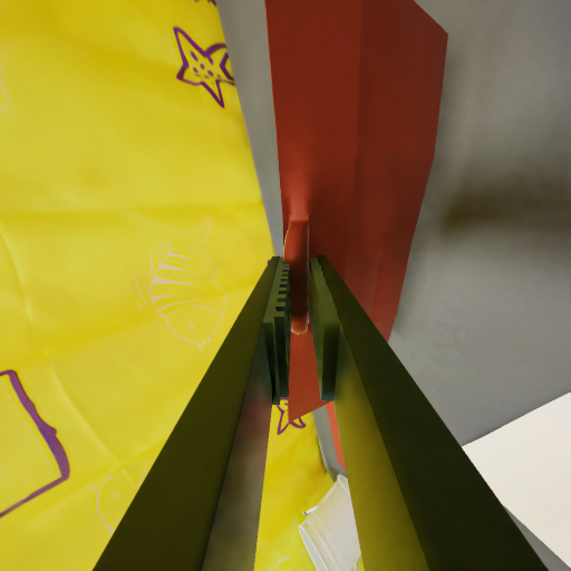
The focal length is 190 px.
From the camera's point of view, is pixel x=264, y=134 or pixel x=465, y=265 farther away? I think pixel x=264, y=134.
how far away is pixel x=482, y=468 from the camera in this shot Roughly 0.186 m.
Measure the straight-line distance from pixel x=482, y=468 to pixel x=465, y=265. I get 0.199 m.
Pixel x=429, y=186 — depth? Close to 0.156 m.
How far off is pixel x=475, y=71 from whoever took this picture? About 0.121 m from the camera.
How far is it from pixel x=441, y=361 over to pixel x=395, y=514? I'd say 0.229 m.
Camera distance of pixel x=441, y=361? I'd estimate 0.189 m.
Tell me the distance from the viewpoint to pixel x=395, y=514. The camera is 0.017 m from pixel x=395, y=514.
